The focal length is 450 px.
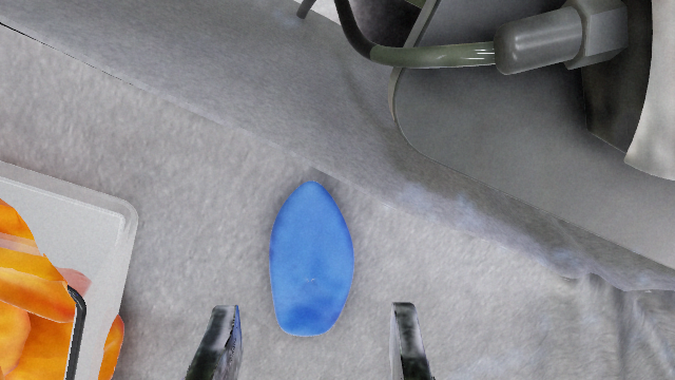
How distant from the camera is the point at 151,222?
167 mm

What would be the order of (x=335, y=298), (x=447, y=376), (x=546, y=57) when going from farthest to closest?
(x=447, y=376) > (x=335, y=298) > (x=546, y=57)

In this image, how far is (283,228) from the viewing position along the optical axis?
0.524 ft

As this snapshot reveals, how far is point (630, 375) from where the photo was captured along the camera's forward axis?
0.190m

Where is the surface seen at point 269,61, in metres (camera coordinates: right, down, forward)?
(-0.030, -0.056, 0.199)

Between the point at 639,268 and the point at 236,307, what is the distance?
162mm

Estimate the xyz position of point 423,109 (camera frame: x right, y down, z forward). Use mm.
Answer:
(29, -27, 151)

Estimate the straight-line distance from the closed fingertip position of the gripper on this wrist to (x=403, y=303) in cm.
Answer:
2.9

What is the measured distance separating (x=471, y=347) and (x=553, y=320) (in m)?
0.035

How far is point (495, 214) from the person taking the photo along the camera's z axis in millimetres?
188

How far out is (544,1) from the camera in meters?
0.137

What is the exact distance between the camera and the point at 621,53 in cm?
11.9

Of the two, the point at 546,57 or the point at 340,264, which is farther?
the point at 340,264

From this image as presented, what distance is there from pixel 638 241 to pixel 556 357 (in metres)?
0.060

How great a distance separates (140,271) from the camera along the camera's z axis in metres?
0.176

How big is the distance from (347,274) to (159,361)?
0.094 m

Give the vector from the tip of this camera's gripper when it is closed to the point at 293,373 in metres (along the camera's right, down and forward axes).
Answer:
(-0.012, 0.038, 0.057)

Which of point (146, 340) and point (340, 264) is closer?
point (340, 264)

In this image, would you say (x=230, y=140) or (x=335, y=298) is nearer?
(x=230, y=140)

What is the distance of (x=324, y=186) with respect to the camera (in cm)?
15.9

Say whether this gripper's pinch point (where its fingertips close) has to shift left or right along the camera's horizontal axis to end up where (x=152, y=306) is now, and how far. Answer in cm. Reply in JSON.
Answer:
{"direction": "left", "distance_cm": 6.8}

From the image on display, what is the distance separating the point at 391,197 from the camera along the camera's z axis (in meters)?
0.164

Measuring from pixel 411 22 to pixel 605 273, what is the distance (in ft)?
2.396

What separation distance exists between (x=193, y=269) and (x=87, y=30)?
9.2 cm

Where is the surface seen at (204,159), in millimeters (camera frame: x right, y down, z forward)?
(-46, -10, 156)

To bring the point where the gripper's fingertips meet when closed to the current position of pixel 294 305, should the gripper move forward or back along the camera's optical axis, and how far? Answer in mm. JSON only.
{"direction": "forward", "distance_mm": 35}

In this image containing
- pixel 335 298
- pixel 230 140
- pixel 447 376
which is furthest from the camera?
pixel 447 376
